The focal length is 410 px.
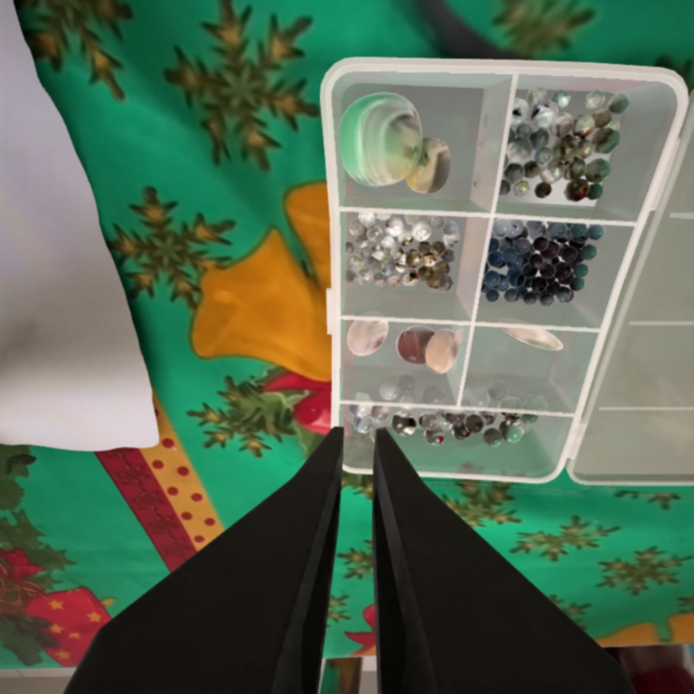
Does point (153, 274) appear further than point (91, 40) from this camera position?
Yes

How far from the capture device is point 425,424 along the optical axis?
0.167 meters

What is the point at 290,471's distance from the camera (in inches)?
8.06

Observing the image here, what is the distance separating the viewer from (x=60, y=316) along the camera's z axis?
16.3 cm

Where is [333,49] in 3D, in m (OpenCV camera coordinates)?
(-0.004, -0.088, 0.122)

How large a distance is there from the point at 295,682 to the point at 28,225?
167 millimetres

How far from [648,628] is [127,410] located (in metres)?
0.323

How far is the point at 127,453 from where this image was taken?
205 millimetres

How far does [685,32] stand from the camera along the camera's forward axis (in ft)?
0.384

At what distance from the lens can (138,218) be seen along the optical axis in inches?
5.77

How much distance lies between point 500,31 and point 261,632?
152 millimetres

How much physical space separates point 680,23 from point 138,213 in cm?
17.5

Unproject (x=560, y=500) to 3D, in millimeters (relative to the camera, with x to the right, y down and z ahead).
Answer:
(106, 76, 205)

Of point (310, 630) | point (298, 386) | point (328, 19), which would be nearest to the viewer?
point (310, 630)

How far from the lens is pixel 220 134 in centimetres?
13.2

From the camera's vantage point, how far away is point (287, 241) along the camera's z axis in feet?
0.489

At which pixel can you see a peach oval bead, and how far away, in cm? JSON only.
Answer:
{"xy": [440, 356], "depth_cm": 14.5}
